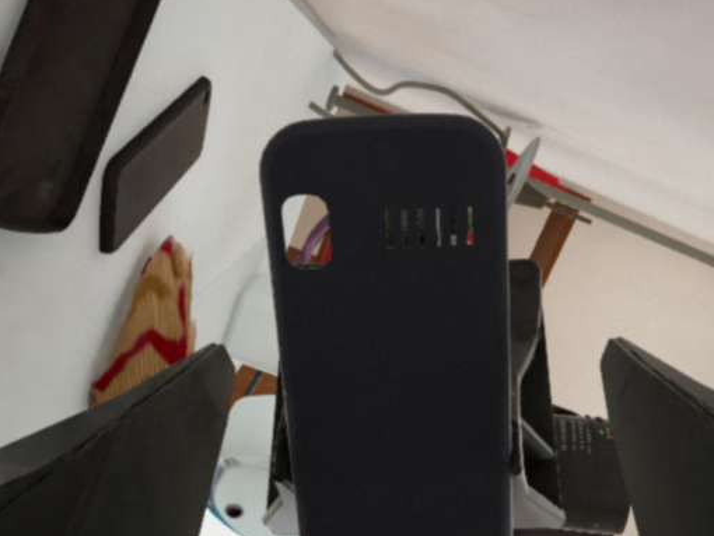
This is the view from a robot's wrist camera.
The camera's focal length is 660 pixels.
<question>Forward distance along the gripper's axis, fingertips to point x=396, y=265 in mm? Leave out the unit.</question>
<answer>9</answer>
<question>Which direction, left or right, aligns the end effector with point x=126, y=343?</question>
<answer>left</answer>
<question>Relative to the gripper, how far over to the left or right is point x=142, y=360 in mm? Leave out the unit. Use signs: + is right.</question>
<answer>-160</answer>
